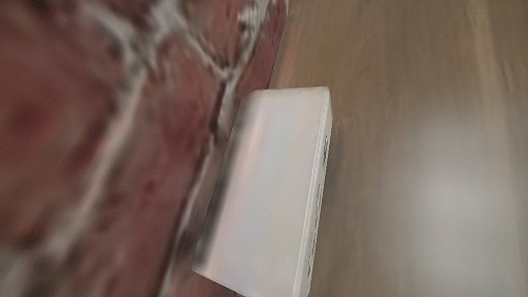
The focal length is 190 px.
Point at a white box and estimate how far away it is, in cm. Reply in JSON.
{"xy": [286, 186], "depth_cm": 11.9}
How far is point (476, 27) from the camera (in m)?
0.16
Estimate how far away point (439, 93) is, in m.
0.15
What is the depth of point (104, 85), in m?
0.08
